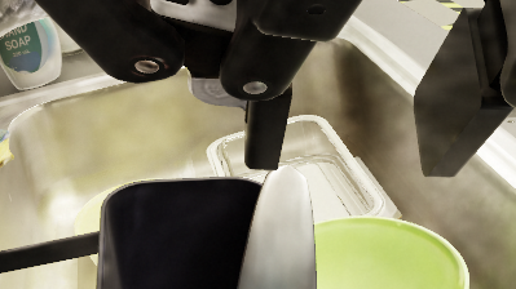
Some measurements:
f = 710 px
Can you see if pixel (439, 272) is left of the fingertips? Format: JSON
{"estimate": false}

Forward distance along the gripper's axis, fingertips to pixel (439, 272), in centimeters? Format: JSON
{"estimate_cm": 35.2}

